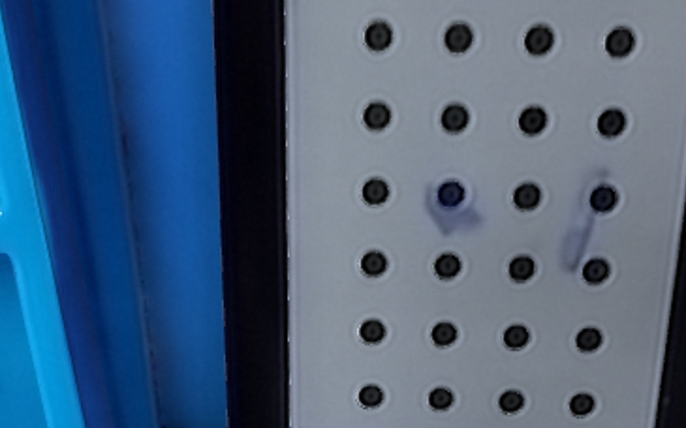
Would you say the surface at (596, 338) lies more than 30 cm from where the camera is? Reply YES or NO.
Answer: NO
Now find how far the surface at (596, 338) is from the surface at (305, 156). I need it in centimetres.
Answer: 4.7
How far does the camera sit from the surface at (6, 149)? I need it in centimetres.
Answer: 12.1
